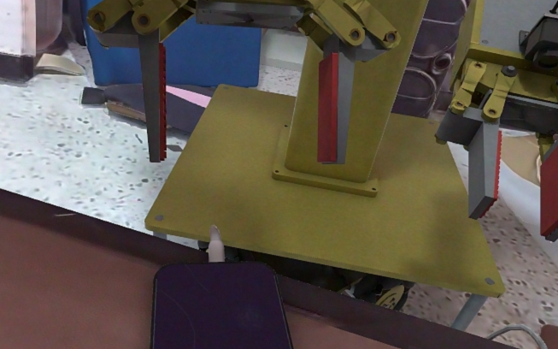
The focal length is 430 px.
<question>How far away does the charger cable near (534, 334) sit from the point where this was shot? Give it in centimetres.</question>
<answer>About 26.0 centimeters.</answer>
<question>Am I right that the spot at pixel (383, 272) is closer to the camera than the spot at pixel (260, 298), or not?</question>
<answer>No.</answer>
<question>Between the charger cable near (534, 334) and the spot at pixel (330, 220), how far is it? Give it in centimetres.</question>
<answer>About 40.2 centimeters.</answer>
